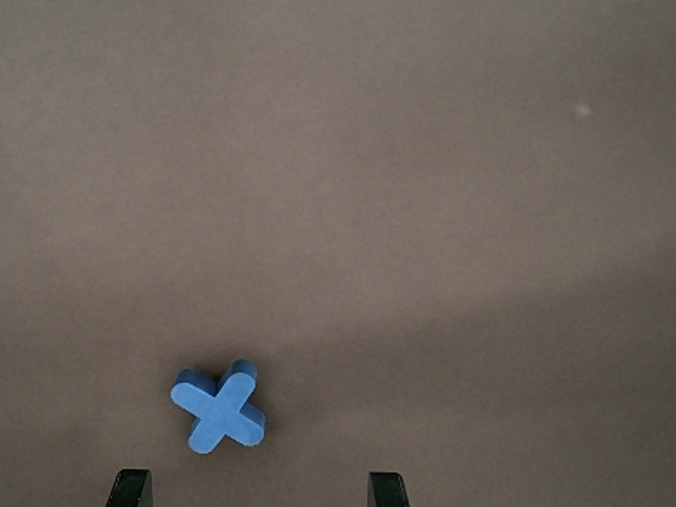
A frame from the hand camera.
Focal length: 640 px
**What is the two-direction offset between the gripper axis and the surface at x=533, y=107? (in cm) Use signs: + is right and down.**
[6.9, -8.5]

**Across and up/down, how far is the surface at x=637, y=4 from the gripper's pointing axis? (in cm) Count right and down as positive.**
[9.2, -11.1]

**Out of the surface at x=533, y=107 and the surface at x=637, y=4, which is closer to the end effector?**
surface at x=533, y=107

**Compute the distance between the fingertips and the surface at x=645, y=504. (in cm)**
13.2

